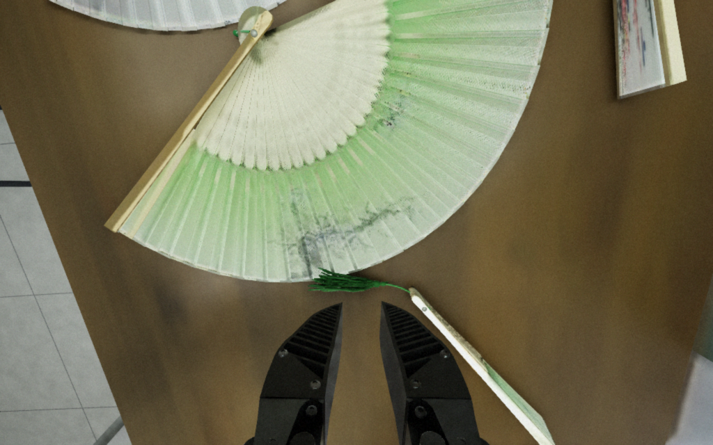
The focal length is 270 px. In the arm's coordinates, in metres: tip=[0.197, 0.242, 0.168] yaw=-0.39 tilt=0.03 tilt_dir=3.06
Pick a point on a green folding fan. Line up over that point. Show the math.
Green folding fan: pixel (356, 170)
Spot straight below the gripper: (362, 260)
Error right in the image ≈ -0.005 m
Error up in the image ≈ 0.080 m
Image right, in the arm's axes = (cos(yaw), sin(yaw)) = (cos(-0.39), sin(-0.39)) = (0.925, -0.380)
Image up, in the arm's axes = (-sin(yaw), cos(yaw)) = (0.380, 0.925)
Move = error right × image right + error up × image up = -0.005 × (0.925, -0.380) + 0.080 × (0.380, 0.925) = (0.026, 0.076) m
Goal = tip + move = (0.197, 0.242) + (0.026, 0.076) = (0.223, 0.318) m
Length of the move = √(0.026² + 0.076²) = 0.080 m
Lined up already (within 0.02 m)? 0.080 ≥ 0.02, so no
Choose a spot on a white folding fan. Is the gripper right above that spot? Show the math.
White folding fan: pixel (645, 49)
Spot straight below the gripper: (362, 260)
Error right in the image ≈ 0.184 m
Error up in the image ≈ 0.159 m
Image right, in the arm's axes = (cos(yaw), sin(yaw)) = (cos(-0.39), sin(-0.39)) = (0.925, -0.380)
Image up, in the arm's axes = (-sin(yaw), cos(yaw)) = (0.380, 0.925)
Move = error right × image right + error up × image up = 0.184 × (0.925, -0.380) + 0.159 × (0.380, 0.925) = (0.231, 0.077) m
Goal = tip + move = (0.197, 0.242) + (0.231, 0.077) = (0.428, 0.319) m
Length of the move = √(0.231² + 0.077²) = 0.243 m
Lined up (within 0.02 m)? 0.243 ≥ 0.02, so no
